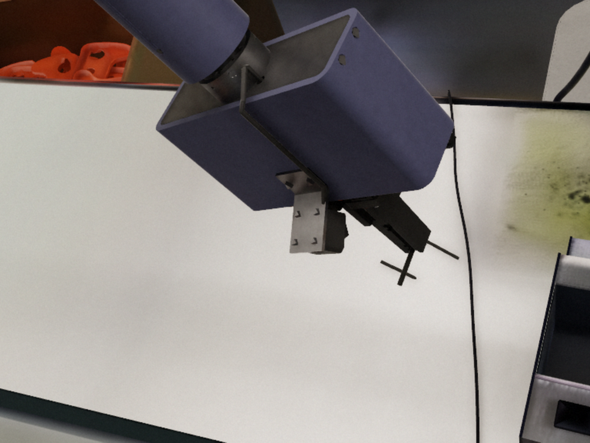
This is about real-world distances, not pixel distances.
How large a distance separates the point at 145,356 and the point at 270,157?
33.2 centimetres

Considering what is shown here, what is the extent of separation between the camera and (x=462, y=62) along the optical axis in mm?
1769

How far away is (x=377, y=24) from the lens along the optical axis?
1.918m

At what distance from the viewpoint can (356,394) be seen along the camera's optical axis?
603 mm

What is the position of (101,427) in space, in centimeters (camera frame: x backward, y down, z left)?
(-65.3, 17.8, 16.7)

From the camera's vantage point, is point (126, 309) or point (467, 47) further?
point (467, 47)

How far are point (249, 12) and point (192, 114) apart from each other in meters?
1.217

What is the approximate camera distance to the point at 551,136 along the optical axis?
2.262 ft

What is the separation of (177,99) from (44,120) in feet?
1.657

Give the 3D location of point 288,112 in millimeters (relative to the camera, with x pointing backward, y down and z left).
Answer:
(-363, -52, 3)

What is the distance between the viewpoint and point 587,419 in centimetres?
40.6

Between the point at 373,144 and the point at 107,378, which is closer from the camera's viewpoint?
the point at 373,144

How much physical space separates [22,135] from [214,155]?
21.04 inches

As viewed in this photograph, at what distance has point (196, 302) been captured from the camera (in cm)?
69.3

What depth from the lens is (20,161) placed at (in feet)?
2.838

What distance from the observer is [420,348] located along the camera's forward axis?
61.0 centimetres
